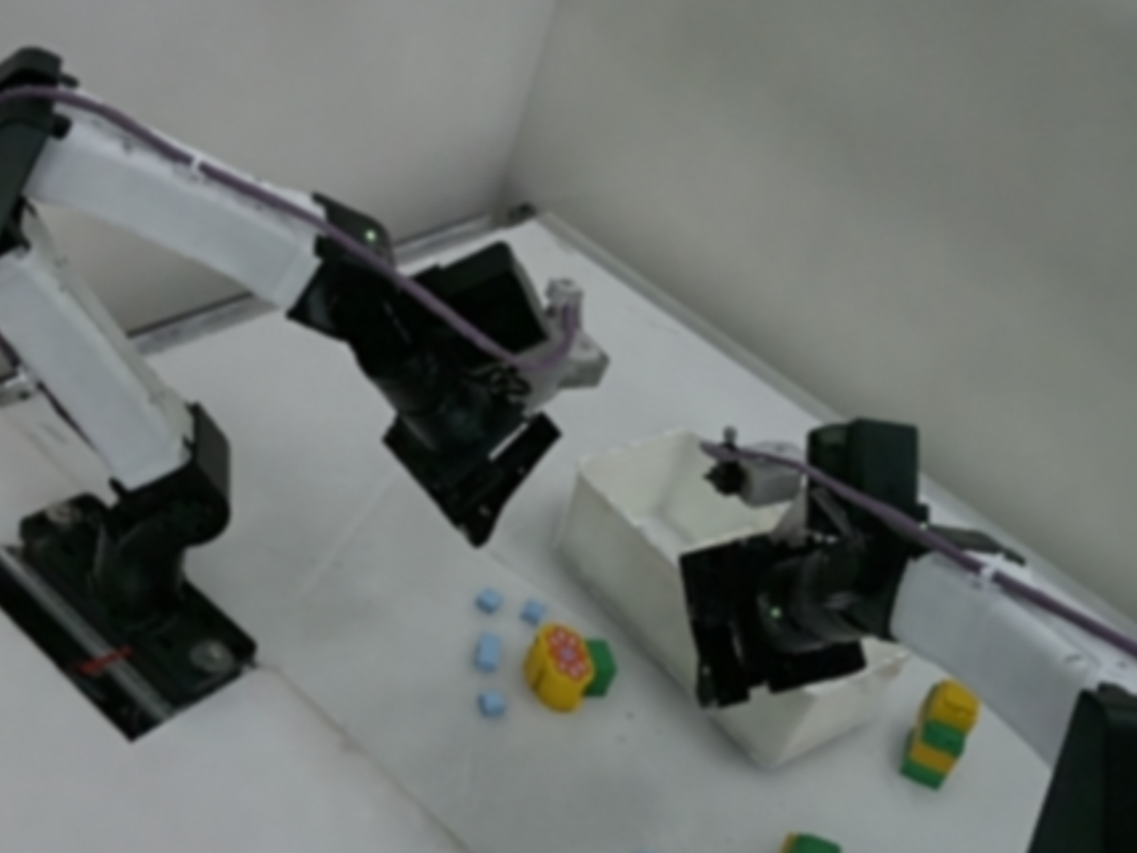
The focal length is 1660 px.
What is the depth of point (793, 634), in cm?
101.3
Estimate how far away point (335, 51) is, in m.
1.540
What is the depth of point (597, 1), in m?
1.750
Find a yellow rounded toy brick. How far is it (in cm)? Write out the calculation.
Pixel: (563, 655)
Endpoints: (542, 704), (575, 630)
Apparent size = √((575 − 542)² + (704 − 630)²) = 81 px
Physical size ≈ 6.4 cm
Distance = focal length × physical size / apparent size = 1660 × 6.4 / 81 = 131.2 cm
